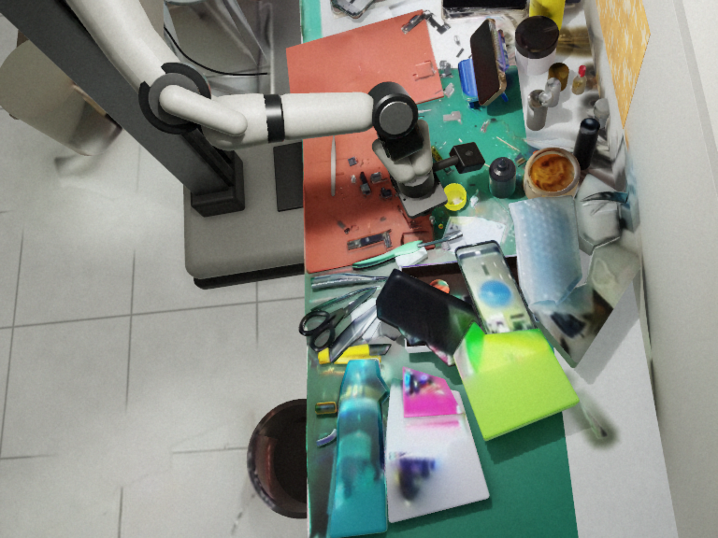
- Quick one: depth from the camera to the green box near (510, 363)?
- 1018 millimetres
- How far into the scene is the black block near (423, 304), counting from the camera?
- 1077 millimetres
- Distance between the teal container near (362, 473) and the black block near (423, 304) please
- 276 millimetres
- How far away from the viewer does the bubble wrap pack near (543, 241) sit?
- 1071 millimetres
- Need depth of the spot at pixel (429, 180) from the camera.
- 1034 millimetres
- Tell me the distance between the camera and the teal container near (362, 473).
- 1057 millimetres
